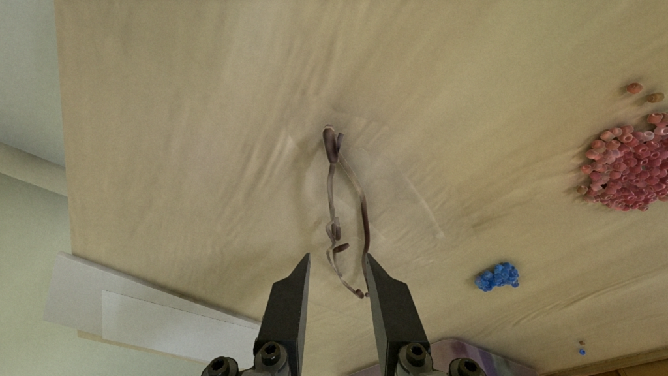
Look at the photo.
<question>Point (645, 197), left of the hand or right of it?</question>
<answer>Right.</answer>
<question>Estimate the straight-line distance from the gripper tips to point (363, 203).</question>
<answer>0.034 m.</answer>
<question>Point (638, 373), left of the hand or right of it?</question>
<answer>Right.</answer>
<question>How far must the jaws travel forward to reach the level of point (645, 197)?</question>
<answer>0.006 m.</answer>
<question>Robot self-check: advance 0.1 m in gripper direction; still short of point (638, 373)?</question>
<answer>No.</answer>
<question>Tell me whether the hand should shift up or down, as the wrist camera sees it, to point at point (638, 373).</question>
<answer>Down.</answer>
